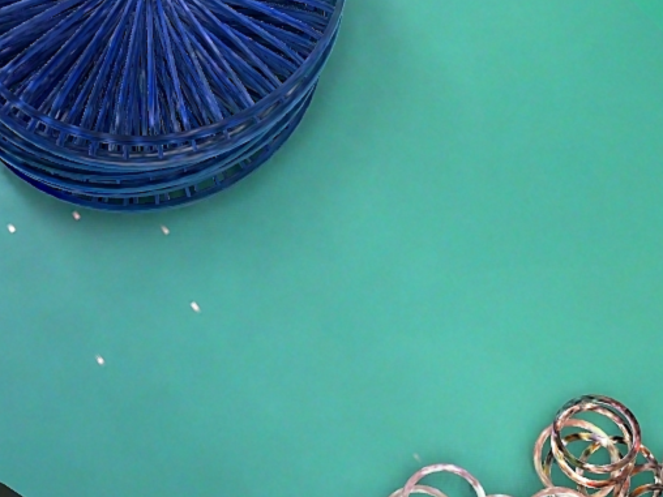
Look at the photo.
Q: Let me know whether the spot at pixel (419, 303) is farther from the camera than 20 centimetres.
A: yes
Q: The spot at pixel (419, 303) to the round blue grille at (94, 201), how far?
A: 12.9 centimetres
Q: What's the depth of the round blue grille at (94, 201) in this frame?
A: 36.7 centimetres
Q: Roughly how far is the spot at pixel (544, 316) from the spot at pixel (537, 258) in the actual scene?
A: 2.3 centimetres
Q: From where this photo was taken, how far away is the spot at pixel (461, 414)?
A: 34.9 centimetres
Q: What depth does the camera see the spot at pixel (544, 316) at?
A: 36.2 centimetres
